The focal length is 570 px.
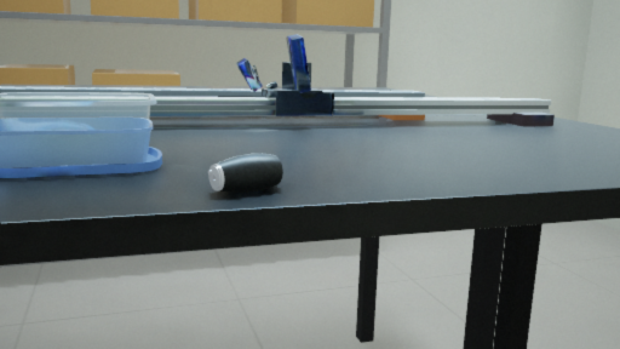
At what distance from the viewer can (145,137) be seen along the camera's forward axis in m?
0.450

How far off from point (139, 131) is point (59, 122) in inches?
3.84

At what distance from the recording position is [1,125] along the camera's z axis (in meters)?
0.471

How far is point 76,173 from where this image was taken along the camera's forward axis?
16.78 inches

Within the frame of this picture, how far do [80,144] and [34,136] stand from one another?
0.105 feet

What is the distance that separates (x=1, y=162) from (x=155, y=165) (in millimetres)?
109

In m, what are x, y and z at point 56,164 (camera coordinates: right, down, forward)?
(-0.192, -0.008, 0.429)

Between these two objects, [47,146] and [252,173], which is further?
[47,146]

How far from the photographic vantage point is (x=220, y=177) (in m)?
0.374

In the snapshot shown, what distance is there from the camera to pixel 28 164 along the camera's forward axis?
421 millimetres

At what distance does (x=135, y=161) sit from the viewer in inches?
17.65

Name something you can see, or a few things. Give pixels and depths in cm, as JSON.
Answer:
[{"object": "clear container", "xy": [30, 103], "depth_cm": 48.2}, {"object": "blue container", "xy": [28, 136], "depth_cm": 41.4}, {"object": "black barrel-shaped cylinder", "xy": [262, 171], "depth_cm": 38.7}]

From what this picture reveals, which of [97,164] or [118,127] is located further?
[118,127]

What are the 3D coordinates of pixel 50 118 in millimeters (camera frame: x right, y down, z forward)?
(-224, -48, 487)

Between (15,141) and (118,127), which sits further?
(118,127)

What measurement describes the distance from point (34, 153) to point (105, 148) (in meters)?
0.050

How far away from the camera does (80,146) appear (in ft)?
1.410

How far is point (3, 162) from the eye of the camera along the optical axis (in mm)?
417
